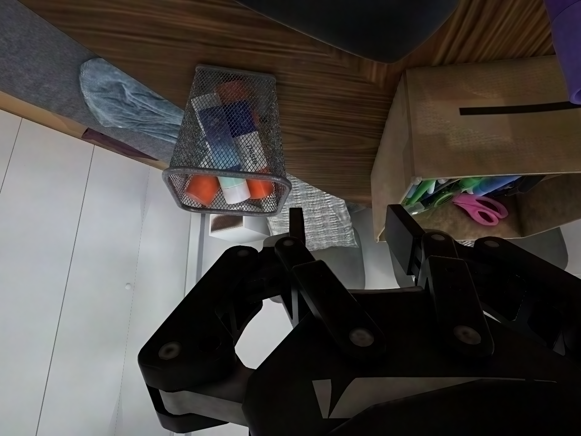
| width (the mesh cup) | 8.0 cm |
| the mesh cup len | 13.4 cm |
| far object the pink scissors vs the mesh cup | The pink scissors |
